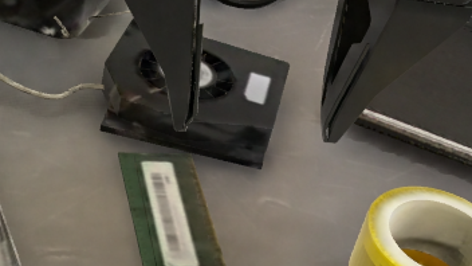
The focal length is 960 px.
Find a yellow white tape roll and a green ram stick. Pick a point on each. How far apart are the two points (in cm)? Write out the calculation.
Yellow white tape roll: at (471, 241), depth ~ 31.6 cm
Green ram stick: at (189, 233), depth ~ 32.4 cm
Difference in the image plane ~ 9.4 cm
Depth difference = 32.4 - 31.6 = 0.8 cm
Distance = sqrt(difference in the image plane**2 + depth difference**2) = sqrt(9.4**2 + 0.8**2) = 9.4 cm
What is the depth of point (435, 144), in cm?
39.8
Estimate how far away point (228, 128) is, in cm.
36.6
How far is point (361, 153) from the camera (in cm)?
39.6
